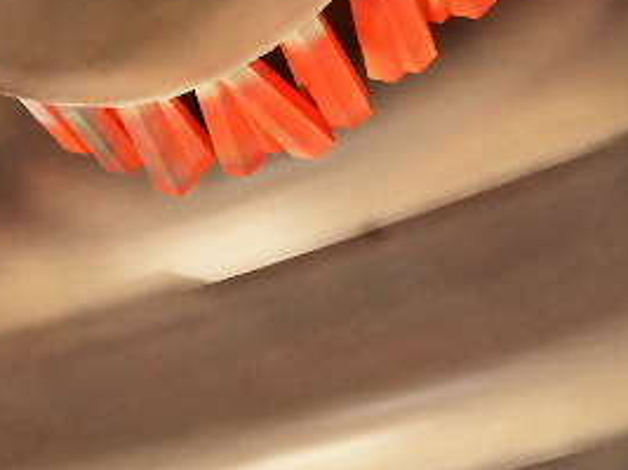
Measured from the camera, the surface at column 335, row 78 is 10.0 centimeters away.
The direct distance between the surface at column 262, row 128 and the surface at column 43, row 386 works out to 4.2 centimeters.
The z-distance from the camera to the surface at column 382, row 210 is 11.6 centimeters.
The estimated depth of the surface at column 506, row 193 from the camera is 11.4 centimeters.
